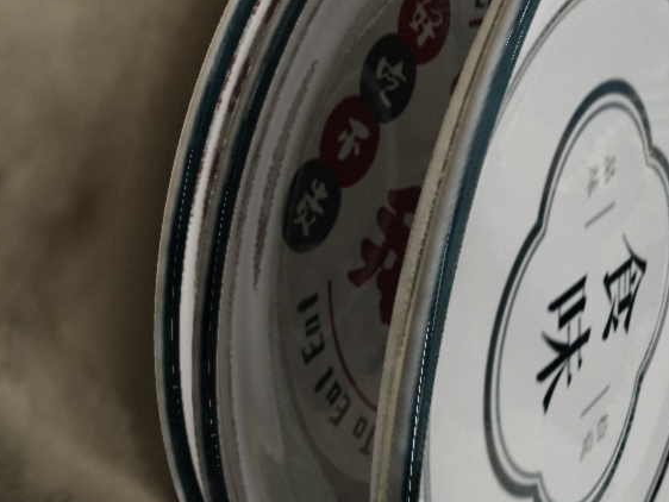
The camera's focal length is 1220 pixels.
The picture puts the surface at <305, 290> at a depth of 0.247 m.
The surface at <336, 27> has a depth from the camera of 0.229 m.
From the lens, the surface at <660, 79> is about 0.244 m away.
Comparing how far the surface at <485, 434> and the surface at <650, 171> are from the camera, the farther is the surface at <650, 171>.
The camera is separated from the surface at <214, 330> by 0.199 m.
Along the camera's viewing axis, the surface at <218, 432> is 0.206 m out.
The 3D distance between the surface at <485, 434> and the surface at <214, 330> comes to 0.048 m.
